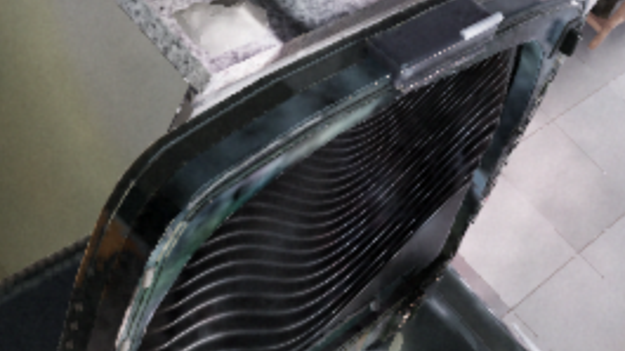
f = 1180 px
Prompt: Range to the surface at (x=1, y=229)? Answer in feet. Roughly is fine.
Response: roughly 7ft

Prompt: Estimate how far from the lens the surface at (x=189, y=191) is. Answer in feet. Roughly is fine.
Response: roughly 2ft

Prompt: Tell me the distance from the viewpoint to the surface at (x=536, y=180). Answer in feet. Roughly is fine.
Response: roughly 10ft

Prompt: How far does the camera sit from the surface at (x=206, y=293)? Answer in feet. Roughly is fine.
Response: roughly 3ft

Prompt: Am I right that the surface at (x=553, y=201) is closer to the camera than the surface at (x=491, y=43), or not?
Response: no

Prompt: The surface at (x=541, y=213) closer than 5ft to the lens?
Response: no

